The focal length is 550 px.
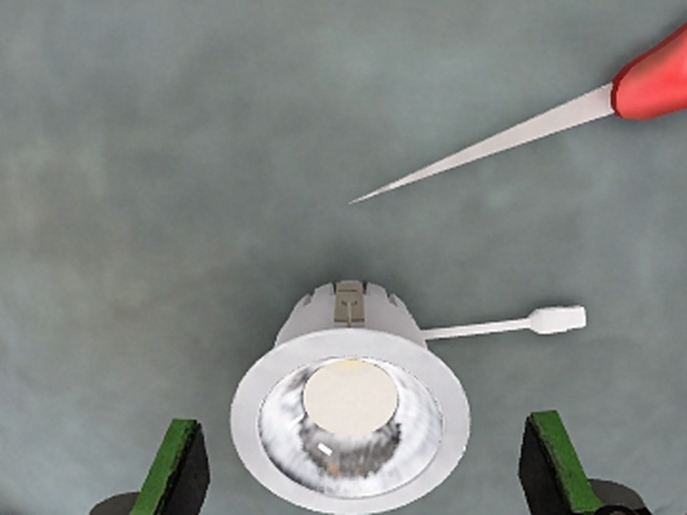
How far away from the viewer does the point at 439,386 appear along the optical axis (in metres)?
0.14

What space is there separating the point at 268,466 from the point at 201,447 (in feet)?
0.07

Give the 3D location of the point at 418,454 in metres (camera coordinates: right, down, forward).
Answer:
(0.022, 0.058, 0.153)

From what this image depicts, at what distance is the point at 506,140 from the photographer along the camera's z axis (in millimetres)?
166

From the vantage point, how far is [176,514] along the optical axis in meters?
0.12

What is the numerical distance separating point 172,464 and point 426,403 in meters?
0.07

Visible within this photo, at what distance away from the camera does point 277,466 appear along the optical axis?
5.94 inches

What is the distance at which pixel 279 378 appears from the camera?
138 mm

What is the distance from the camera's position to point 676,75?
0.15 metres

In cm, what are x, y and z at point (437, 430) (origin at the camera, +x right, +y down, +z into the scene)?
(2.6, 4.8, 14.7)

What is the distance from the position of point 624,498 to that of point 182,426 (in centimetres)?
11.0

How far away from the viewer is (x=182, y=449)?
0.418ft

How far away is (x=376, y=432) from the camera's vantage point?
16.4 cm

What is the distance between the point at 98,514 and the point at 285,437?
6.2 cm

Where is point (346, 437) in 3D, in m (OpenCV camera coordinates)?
(0.001, 0.056, 0.165)

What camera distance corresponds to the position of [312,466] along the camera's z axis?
0.520 feet
